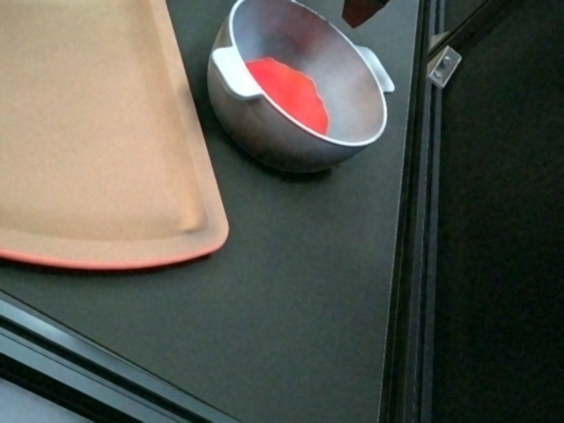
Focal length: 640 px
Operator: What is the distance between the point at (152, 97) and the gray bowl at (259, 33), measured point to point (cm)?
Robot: 10.9
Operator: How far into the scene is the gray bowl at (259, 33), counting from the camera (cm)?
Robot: 44.4
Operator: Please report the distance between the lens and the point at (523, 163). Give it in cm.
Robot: 41.2
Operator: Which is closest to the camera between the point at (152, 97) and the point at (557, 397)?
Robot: point at (557, 397)
